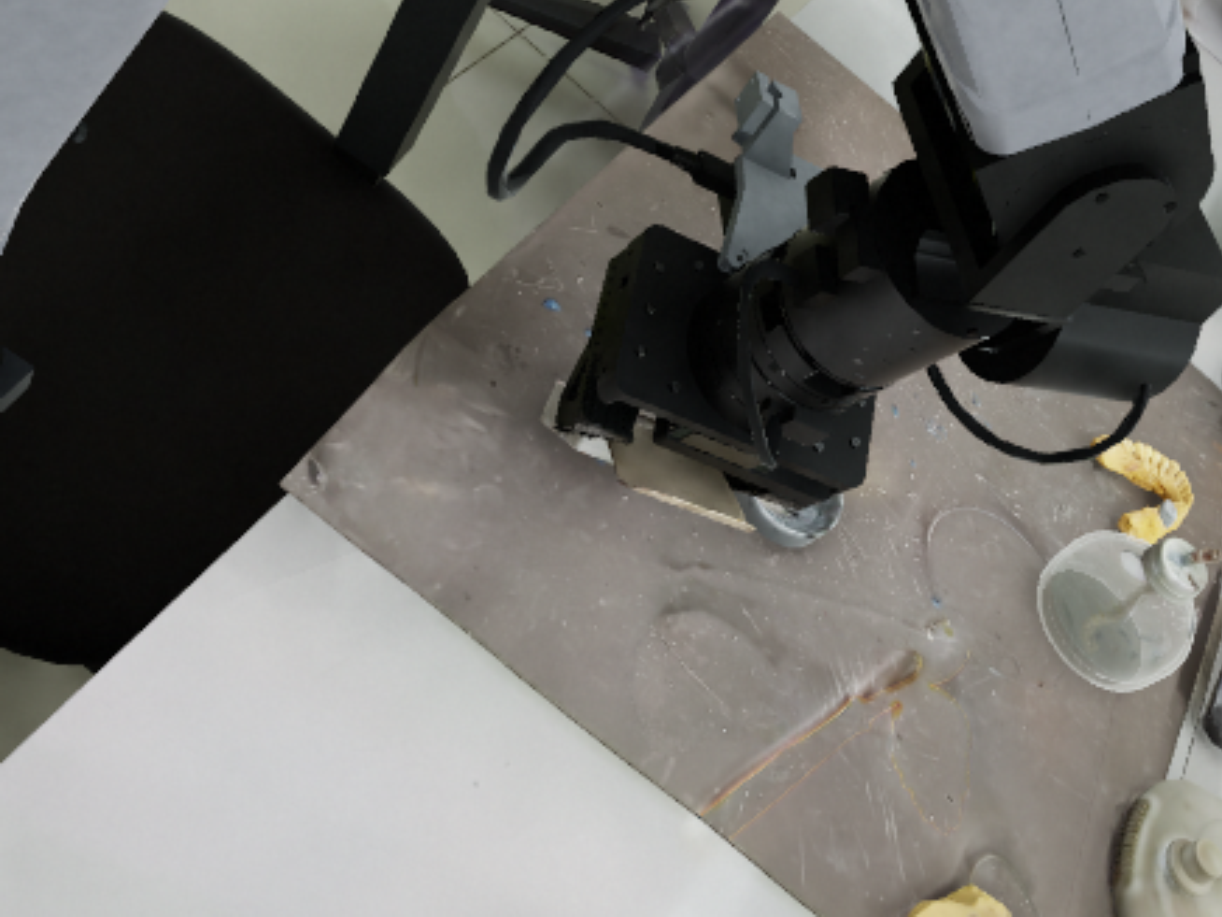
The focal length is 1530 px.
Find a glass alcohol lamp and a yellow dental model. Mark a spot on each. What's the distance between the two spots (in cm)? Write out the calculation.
Glass alcohol lamp: at (1105, 604), depth ≈ 67.9 cm
Yellow dental model: at (1172, 503), depth ≈ 78.1 cm
Gap across the image ≈ 7.0 cm
Depth gap = 78.1 − 67.9 = 10.2 cm
Distance = √(gap across the image² + depth gap²) = √(7.0² + 10.2²) = 12.4 cm
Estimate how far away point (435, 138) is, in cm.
182.9
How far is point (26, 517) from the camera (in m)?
0.824
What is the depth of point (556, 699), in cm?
55.6
